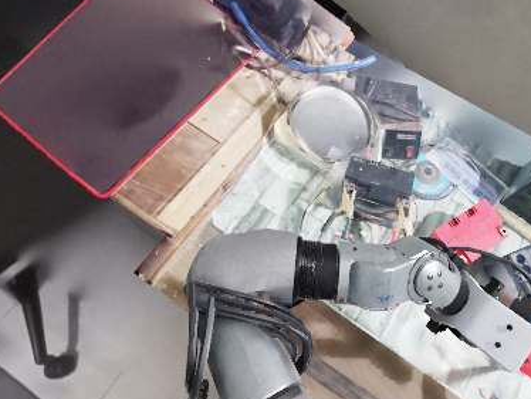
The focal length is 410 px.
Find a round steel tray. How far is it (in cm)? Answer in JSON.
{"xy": [318, 124], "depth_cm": 76.7}
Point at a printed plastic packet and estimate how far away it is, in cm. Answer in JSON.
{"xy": [460, 168], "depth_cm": 79.5}
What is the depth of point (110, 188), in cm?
66.4
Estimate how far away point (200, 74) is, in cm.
78.1
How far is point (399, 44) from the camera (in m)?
1.820
